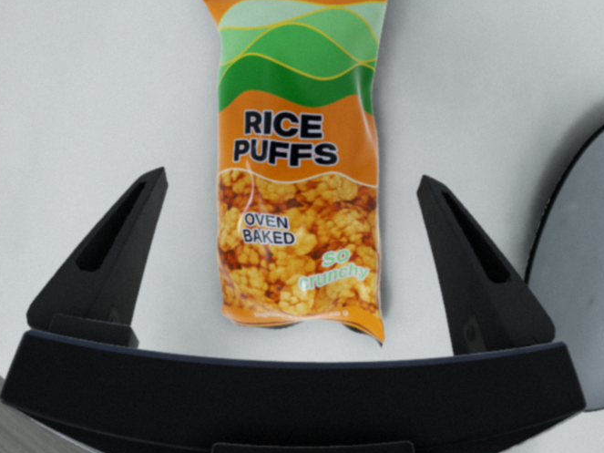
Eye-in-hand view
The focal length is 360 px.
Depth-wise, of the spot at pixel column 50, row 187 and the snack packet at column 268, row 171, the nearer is the snack packet at column 268, row 171.
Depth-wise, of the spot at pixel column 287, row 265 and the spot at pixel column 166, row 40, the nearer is the spot at pixel column 287, row 265.
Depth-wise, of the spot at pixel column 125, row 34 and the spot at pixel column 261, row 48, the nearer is the spot at pixel column 261, row 48.
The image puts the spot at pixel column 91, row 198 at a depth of twenty-two centimetres.
